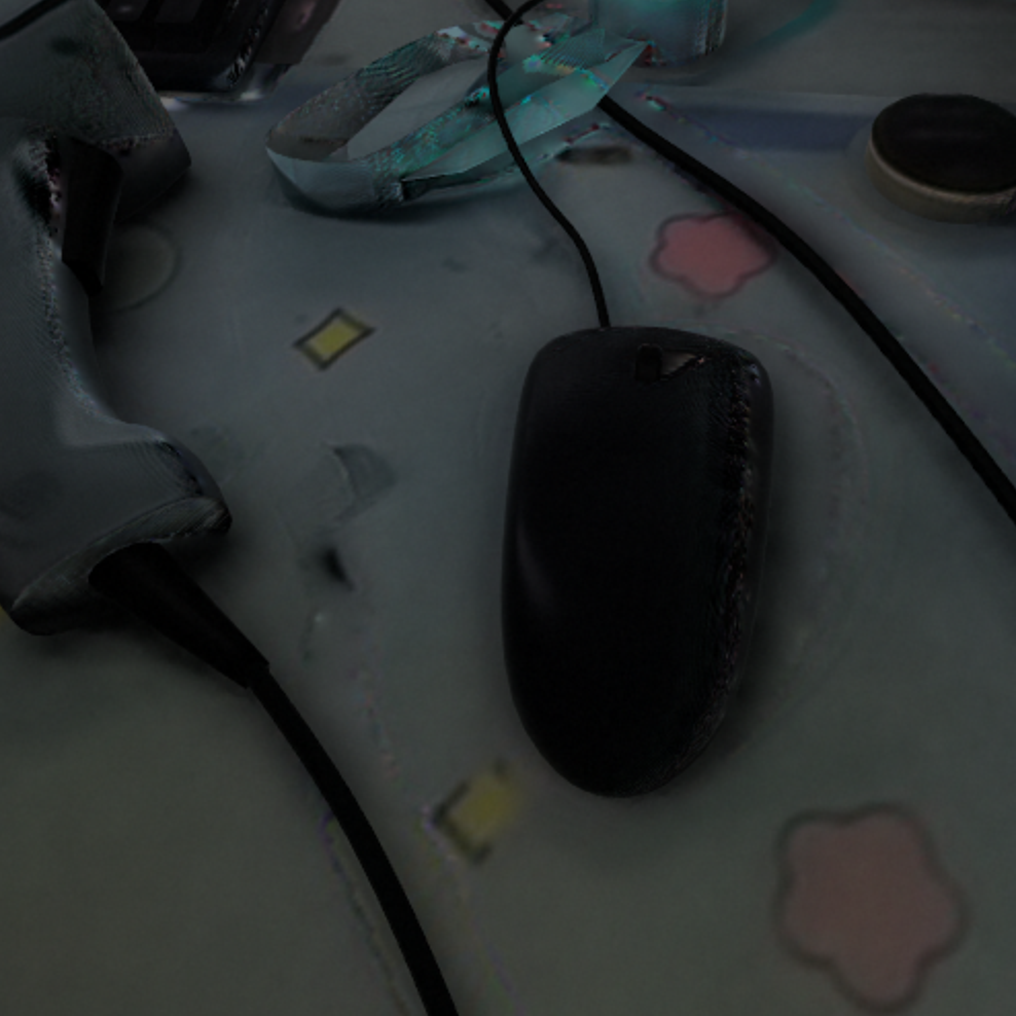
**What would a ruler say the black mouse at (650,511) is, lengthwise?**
roughly 11.2 centimeters

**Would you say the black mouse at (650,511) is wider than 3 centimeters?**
yes

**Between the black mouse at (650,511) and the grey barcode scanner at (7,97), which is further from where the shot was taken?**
the grey barcode scanner

